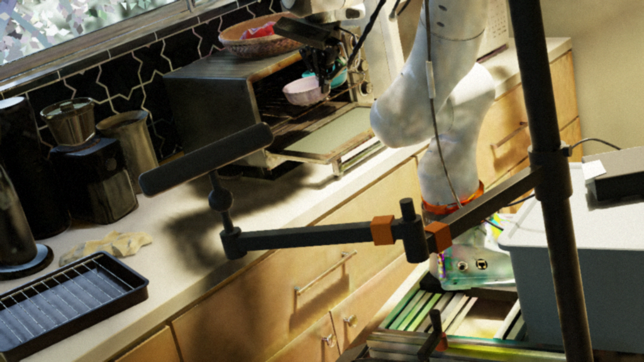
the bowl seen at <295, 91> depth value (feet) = 7.0
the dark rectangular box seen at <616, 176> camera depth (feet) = 5.0
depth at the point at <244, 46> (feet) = 7.1
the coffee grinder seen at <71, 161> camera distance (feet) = 6.8
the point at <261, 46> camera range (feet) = 7.1
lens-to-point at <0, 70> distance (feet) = 7.0
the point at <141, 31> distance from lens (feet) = 8.0
